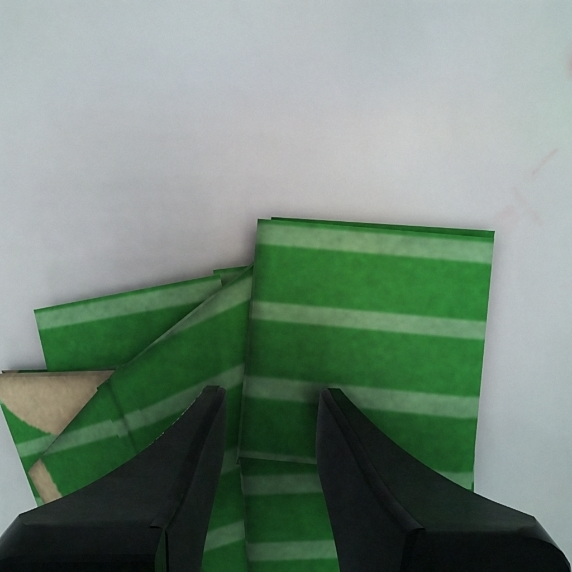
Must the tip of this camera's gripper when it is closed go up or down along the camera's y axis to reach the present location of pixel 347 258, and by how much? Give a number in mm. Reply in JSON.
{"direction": "up", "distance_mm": 50}

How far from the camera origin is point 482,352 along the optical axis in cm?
13.1

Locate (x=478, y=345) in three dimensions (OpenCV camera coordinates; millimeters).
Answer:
(65, 20, 130)

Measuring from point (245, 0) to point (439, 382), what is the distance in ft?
0.500

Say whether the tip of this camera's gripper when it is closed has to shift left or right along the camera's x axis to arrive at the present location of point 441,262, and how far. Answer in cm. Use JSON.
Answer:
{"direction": "right", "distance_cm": 5.6}

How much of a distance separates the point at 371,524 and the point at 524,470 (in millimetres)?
119

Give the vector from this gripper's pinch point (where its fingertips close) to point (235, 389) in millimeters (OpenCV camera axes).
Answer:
(-14, -4, 15)

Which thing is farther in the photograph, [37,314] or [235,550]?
[37,314]

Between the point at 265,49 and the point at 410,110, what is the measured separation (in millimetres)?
58

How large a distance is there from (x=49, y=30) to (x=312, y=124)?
11.6 centimetres

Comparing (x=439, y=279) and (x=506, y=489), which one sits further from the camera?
(x=506, y=489)

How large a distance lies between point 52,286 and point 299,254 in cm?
12.4

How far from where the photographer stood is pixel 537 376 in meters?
0.145

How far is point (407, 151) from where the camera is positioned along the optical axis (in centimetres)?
13.9

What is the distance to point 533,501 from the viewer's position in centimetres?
15.4

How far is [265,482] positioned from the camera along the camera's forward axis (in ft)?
0.433

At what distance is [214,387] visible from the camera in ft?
0.381

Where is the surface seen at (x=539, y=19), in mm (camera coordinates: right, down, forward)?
(82, -86, 124)

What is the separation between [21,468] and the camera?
20.5 centimetres

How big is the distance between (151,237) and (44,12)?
99 millimetres

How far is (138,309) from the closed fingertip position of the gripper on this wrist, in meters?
0.069

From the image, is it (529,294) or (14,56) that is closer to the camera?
(529,294)

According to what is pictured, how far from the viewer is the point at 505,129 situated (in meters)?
0.132

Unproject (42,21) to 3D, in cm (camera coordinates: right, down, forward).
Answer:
(-9.9, -10.8, 15.6)

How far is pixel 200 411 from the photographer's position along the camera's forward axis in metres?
0.099
